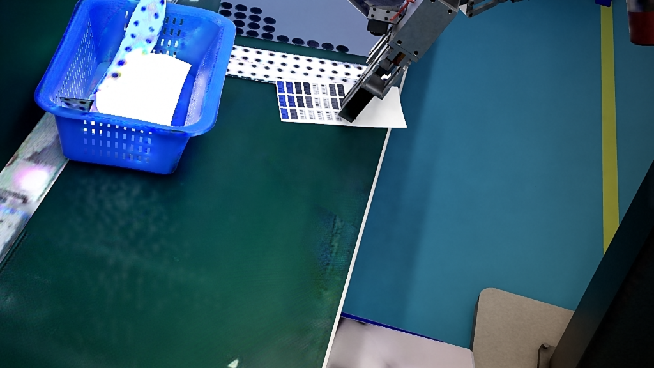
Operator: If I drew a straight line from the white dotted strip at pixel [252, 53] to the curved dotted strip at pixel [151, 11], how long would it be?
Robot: About 0.17 m.
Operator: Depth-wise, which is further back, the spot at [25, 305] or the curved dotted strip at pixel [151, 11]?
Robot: Probably the curved dotted strip at pixel [151, 11].
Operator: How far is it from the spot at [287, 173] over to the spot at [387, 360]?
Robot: About 0.35 m.
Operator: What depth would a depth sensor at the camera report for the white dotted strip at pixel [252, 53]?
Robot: The white dotted strip at pixel [252, 53] sits about 1.34 m away.
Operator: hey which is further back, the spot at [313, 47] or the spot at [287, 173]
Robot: I'd go with the spot at [313, 47].
